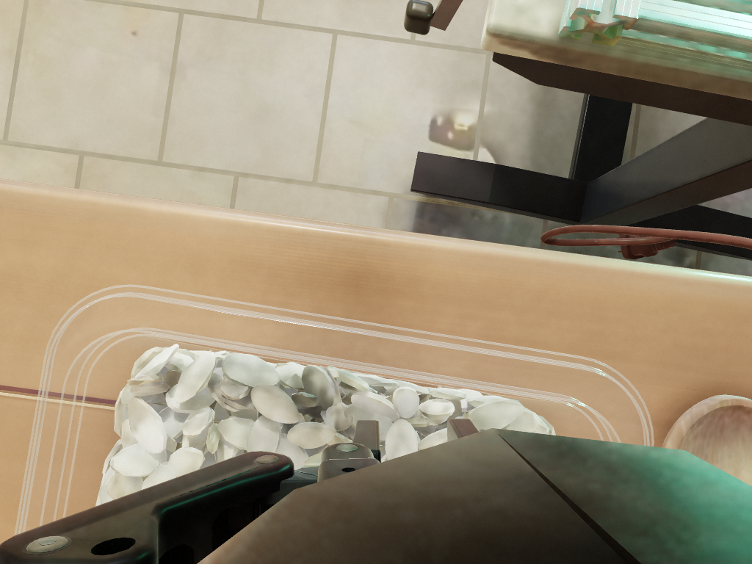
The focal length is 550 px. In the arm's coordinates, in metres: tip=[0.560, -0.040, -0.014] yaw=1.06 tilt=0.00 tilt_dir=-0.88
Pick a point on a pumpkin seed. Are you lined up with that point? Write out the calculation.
Pumpkin seed: at (261, 396)
Spot straight below the gripper: (410, 442)
Error right in the image ~ -0.049 m
Error up in the image ~ 0.015 m
Image right, in the arm's axes = (cos(yaw), sin(yaw)) = (cos(1.06), sin(1.06)) = (0.489, 0.872)
Image up, in the arm's axes = (-sin(yaw), cos(yaw)) = (-0.872, 0.489)
Move = error right * image right + error up * image up = -0.049 * (0.489, 0.872) + 0.015 * (-0.872, 0.489) = (-0.037, -0.035) m
Target = tip + move = (0.560, -0.040) + (-0.037, -0.035) = (0.523, -0.075) m
Length of the move = sqrt((-0.037)**2 + (-0.035)**2) = 0.051 m
Lined up (within 0.02 m)? 0.051 >= 0.02, so no
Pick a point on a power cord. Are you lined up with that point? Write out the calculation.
Power cord: at (642, 241)
Spot straight below the gripper: (410, 442)
Error right in the image ~ 0.199 m
Error up in the image ~ 0.086 m
Image right, in the arm's axes = (cos(yaw), sin(yaw)) = (cos(1.06), sin(1.06)) = (0.489, 0.872)
Image up, in the arm's axes = (-sin(yaw), cos(yaw)) = (-0.872, 0.489)
Move = error right * image right + error up * image up = 0.199 * (0.489, 0.872) + 0.086 * (-0.872, 0.489) = (0.022, 0.216) m
Target = tip + move = (0.560, -0.040) + (0.022, 0.216) = (0.582, 0.176) m
Length of the move = sqrt(0.022**2 + 0.216**2) = 0.217 m
Lined up (within 0.02 m)? 0.217 >= 0.02, so no
